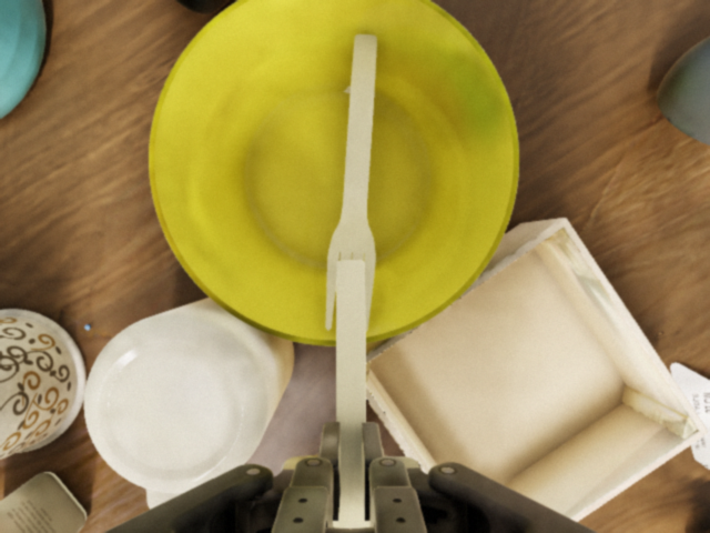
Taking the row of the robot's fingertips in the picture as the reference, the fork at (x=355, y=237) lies above it.
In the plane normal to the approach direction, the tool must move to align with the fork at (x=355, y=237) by 0.1 inches right and 3.4 inches up.
